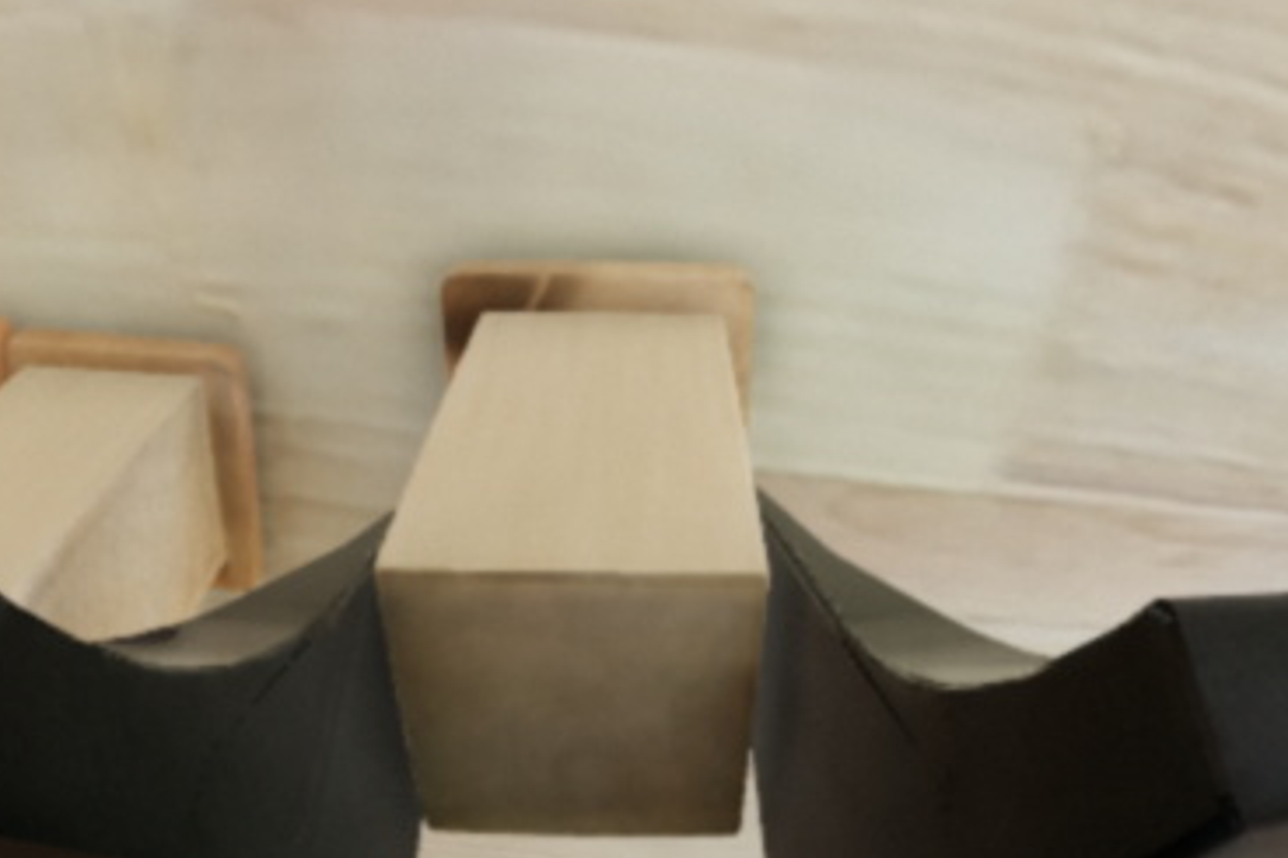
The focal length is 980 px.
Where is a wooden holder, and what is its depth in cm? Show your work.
Location: (593, 663)
Edge pixels: (374, 574), (770, 574)
Apparent size = 770 - 374 = 396 px
Real size ≈ 4.2 cm
Distance from the camera = focal length × real size / apparent size = 980 × 4.2 / 396 = 10.4 cm
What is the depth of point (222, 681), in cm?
6.3
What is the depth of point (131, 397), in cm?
15.9
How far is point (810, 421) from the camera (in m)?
0.189
